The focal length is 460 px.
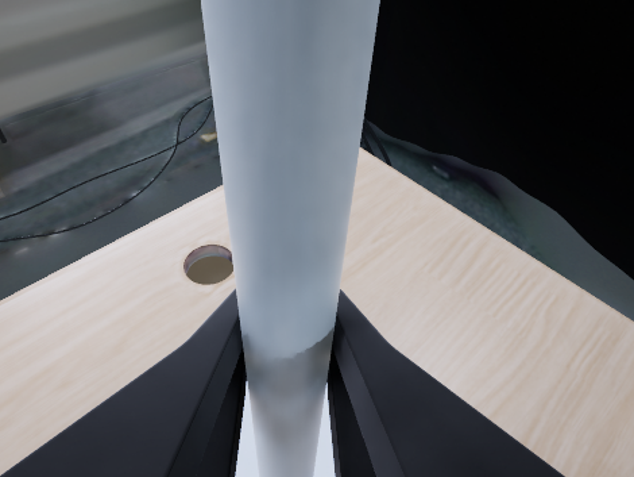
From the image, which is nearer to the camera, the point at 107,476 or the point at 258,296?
the point at 107,476

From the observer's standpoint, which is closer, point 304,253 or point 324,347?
point 304,253

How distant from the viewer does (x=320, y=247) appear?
0.07 meters

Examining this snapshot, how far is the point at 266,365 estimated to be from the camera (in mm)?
92

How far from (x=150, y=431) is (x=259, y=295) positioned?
0.03 m

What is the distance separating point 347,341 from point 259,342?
0.054ft

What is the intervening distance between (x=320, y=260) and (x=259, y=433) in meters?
0.07

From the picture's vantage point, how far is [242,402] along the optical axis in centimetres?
10.5

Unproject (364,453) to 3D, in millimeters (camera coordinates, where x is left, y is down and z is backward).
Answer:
(-9, 43, -96)

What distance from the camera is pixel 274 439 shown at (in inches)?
4.73

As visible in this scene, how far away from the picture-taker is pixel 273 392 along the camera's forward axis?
0.10 metres

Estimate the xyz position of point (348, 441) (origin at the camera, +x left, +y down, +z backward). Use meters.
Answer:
(-0.006, 0.041, -0.097)

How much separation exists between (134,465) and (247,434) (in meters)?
0.28

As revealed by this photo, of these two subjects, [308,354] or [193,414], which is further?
[308,354]

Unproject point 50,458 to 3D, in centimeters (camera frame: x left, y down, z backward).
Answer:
(2.9, 2.4, -5.0)

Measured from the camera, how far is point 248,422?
31.1 centimetres

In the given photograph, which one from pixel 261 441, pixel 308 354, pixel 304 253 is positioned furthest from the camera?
pixel 261 441

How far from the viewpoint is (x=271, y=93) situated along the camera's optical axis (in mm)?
47

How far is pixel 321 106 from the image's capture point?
0.162ft

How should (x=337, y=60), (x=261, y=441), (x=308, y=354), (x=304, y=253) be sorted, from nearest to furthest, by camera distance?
(x=337, y=60)
(x=304, y=253)
(x=308, y=354)
(x=261, y=441)

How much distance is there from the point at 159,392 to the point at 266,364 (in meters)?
0.03

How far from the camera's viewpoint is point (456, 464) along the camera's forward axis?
0.171ft

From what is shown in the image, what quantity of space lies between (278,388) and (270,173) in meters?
0.06
